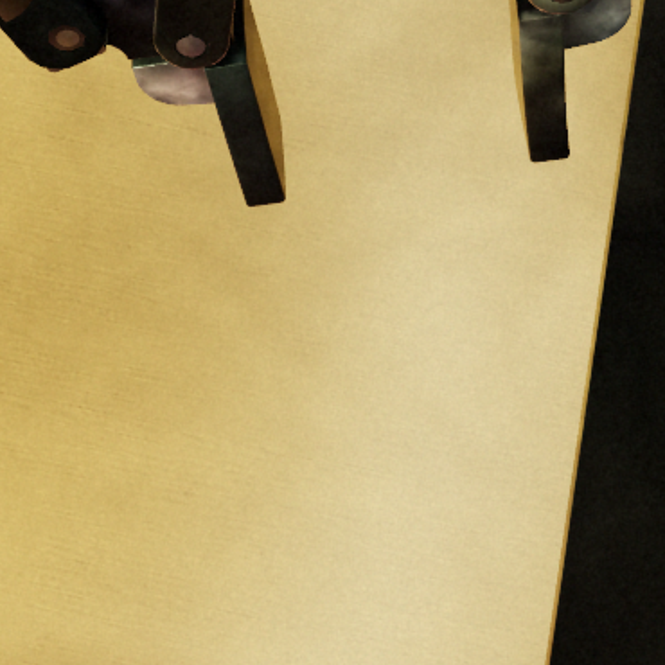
Distance of point (33, 150) from the lens in centimeters? -> 48.7
Which one is farther, camera-wise: point (613, 601) or point (196, 468)? -> point (613, 601)
What's farther from the viewpoint: point (471, 159) or point (629, 164)? -> point (629, 164)
Estimate how far from the lens point (493, 216) is. Measure in centimeters. -> 47.4
what's the real distance point (613, 601) to point (471, 132)
Measure in centimeters. -> 75.2
